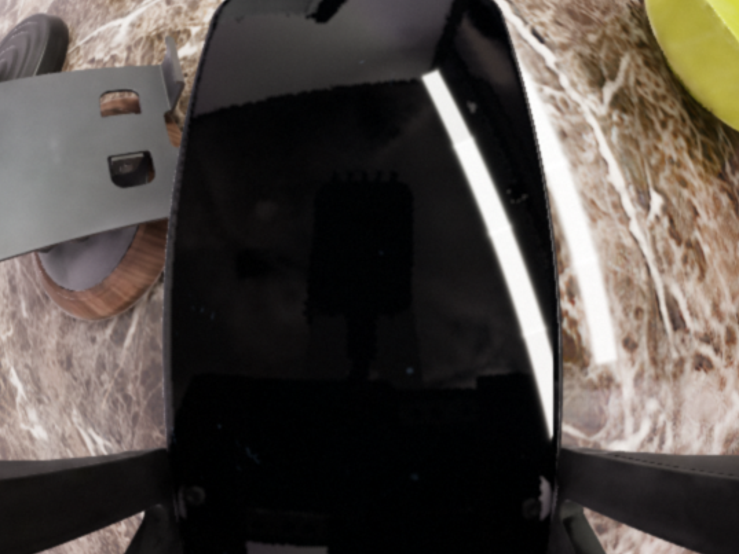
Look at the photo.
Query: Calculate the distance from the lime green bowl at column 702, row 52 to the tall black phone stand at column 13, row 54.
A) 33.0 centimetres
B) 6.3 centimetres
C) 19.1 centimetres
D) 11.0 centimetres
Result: A)
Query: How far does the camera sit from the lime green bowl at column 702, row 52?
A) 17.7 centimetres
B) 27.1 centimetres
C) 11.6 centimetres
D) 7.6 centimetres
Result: D)
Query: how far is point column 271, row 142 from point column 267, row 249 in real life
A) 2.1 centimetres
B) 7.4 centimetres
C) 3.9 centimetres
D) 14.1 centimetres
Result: A)
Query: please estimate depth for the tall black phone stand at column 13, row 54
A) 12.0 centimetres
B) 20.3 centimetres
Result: A)
